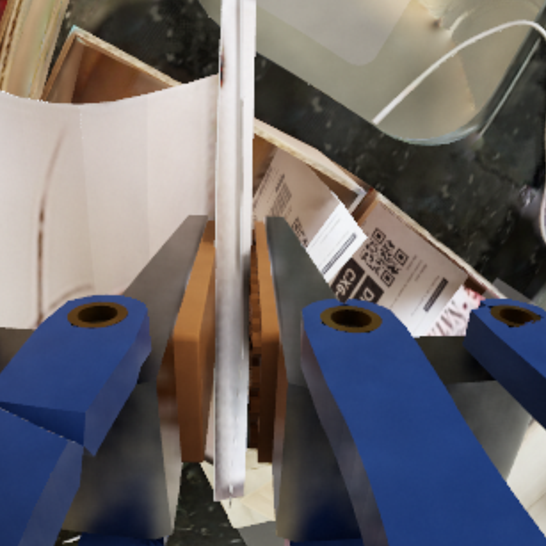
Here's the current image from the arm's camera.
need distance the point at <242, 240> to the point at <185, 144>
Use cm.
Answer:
Straight line: 4.2 cm.
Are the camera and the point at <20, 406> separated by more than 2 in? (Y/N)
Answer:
N.
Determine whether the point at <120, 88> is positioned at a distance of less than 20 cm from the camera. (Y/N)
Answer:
N.
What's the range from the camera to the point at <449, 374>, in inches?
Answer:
1.8 in.
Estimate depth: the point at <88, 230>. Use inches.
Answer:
I'd estimate 5.3 in.
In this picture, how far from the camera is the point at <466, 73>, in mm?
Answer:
That's 427 mm.
